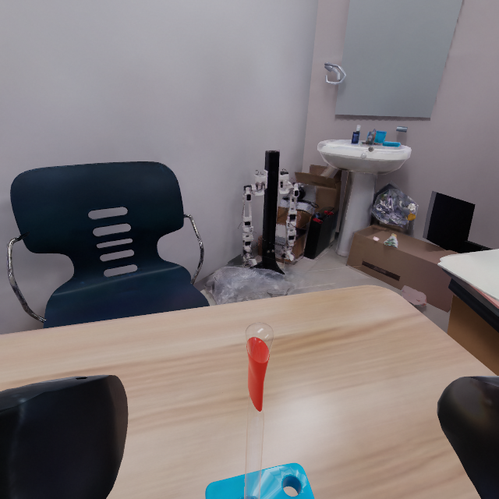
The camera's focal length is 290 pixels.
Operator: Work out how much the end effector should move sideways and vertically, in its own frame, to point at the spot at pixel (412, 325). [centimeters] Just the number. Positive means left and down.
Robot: -19.1, 8.3
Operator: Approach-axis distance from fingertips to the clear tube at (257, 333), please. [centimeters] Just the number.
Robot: 2.4
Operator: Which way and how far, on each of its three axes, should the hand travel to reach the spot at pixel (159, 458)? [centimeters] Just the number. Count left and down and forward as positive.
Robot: 7.6, 13.4, 13.1
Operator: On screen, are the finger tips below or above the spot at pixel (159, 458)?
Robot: above
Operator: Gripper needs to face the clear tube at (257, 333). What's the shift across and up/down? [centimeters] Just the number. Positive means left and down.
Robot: 0.5, -0.4
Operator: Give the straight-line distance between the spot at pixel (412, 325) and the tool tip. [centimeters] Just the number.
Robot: 34.4
